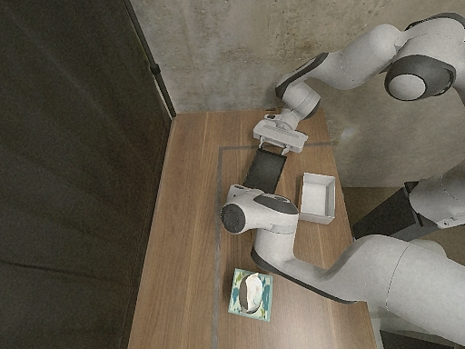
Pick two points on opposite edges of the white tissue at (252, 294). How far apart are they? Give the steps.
Physical size ≈ 11.3 cm
Endpoints: (249, 312), (257, 272)
Size in the image = sqrt((257 - 249)^2 + (312 - 272)^2) = 41 px
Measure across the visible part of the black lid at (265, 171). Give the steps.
Physical size ≈ 11.6 cm
Endpoints: (250, 166), (280, 176)
Size in the image = sqrt((280 - 250)^2 + (176 - 166)^2) = 32 px
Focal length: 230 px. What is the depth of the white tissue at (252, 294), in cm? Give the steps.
Distance from the camera = focal length * physical size / size in the image = 230 * 11.3 / 41 = 63.4 cm
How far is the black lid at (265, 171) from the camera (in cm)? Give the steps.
Distance from the camera = focal length * physical size / size in the image = 230 * 11.6 / 32 = 83.4 cm
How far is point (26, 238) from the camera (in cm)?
40.3
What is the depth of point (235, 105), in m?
1.12
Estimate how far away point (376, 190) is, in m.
1.79
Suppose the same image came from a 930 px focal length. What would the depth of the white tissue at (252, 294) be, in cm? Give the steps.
Distance from the camera = focal length * physical size / size in the image = 930 * 11.3 / 41 = 256.3 cm
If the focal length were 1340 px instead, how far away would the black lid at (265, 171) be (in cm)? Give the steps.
Distance from the camera = focal length * physical size / size in the image = 1340 * 11.6 / 32 = 485.8 cm
